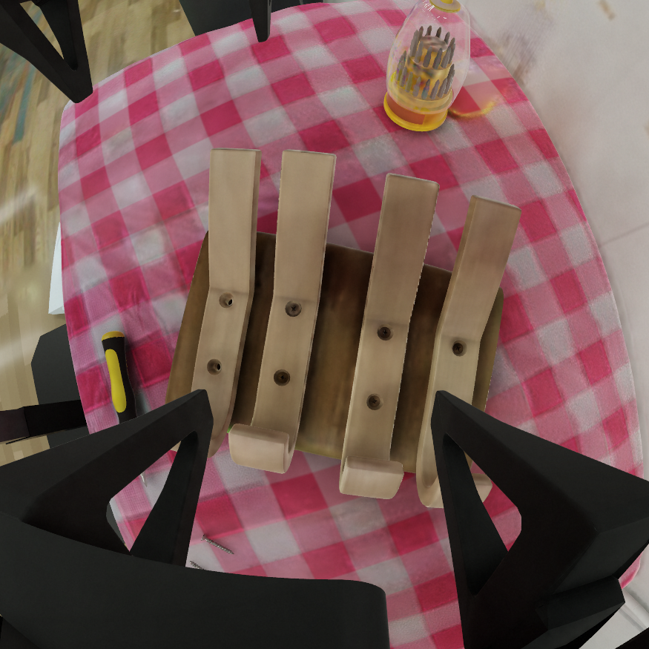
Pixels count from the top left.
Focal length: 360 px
(1) Tell me if the brown wooden block near (349, 354) is beyond 100 millimetres from the camera.
Solution: yes
(2) Tell me if the point at (521, 257) is beyond 99 millimetres from the camera.
Solution: yes
(3) Tell me if the point at (424, 173) is beyond 100 millimetres from the camera.
Solution: yes
(4) Tell me if the point at (131, 199) is beyond 100 millimetres from the camera.
Solution: yes
(5) Tell me if the point at (458, 371) is beyond 90 millimetres from the camera.
Solution: yes
(6) Tell me if the point at (380, 581) is beyond 99 millimetres from the camera.
Solution: yes
